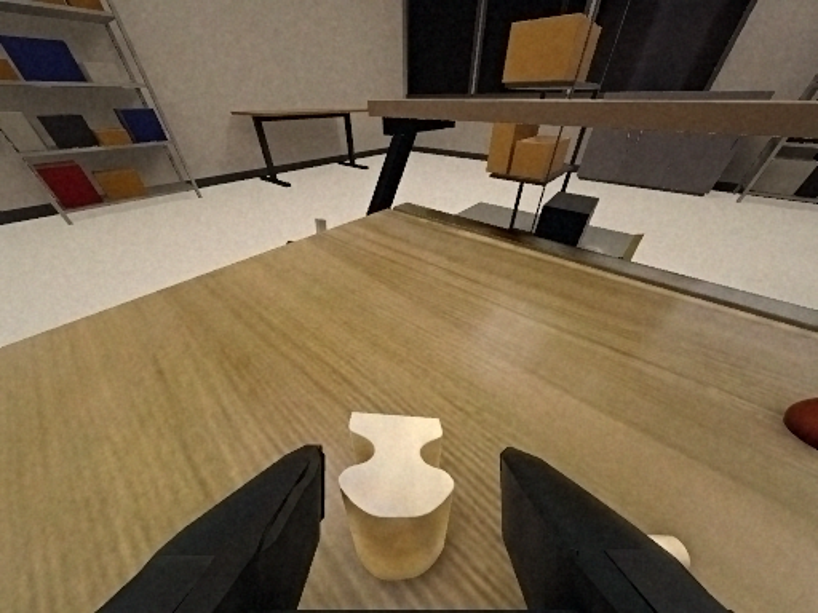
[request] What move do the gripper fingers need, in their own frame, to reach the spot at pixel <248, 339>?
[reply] Left by 4.5 inches, up by 1.3 inches, forward by 4.3 inches.
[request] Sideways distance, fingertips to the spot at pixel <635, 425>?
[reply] Right by 4.6 inches.
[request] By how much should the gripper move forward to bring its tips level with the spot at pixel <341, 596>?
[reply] About 0.5 inches.
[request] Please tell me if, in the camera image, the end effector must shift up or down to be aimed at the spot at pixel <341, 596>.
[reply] Down.
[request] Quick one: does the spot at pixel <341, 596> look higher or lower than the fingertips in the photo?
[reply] Lower.
